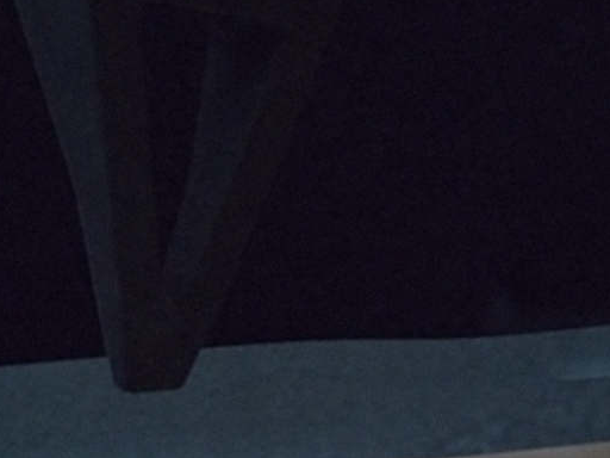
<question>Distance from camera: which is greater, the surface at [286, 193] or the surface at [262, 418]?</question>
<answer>The surface at [262, 418].</answer>
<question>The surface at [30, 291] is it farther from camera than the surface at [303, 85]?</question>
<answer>Yes.</answer>
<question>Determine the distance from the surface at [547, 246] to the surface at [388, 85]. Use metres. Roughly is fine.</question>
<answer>0.2 m.</answer>
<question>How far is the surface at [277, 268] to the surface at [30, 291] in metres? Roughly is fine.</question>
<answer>0.2 m.</answer>
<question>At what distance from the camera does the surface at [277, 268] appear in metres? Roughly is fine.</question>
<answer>1.4 m.</answer>
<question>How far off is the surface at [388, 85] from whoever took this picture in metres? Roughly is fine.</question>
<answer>1.4 m.</answer>
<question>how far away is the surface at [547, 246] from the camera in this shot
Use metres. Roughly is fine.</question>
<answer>1.4 m.</answer>
